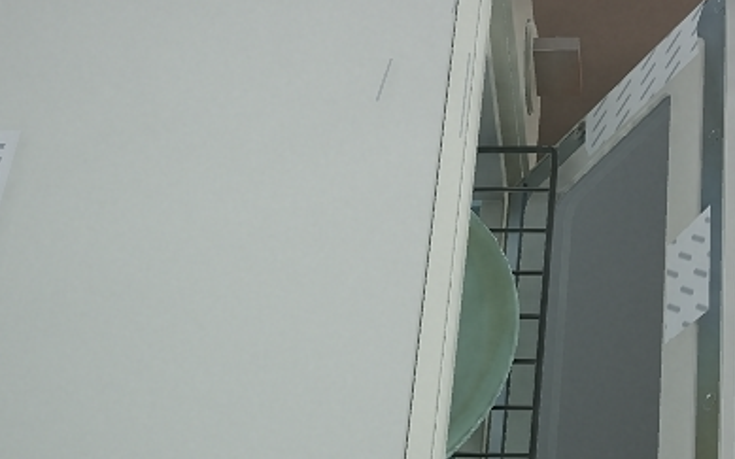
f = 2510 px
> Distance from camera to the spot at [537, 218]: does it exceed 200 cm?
nope
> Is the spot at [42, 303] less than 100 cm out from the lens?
yep
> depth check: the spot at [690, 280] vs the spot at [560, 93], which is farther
the spot at [560, 93]
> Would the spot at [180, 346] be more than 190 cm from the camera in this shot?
nope
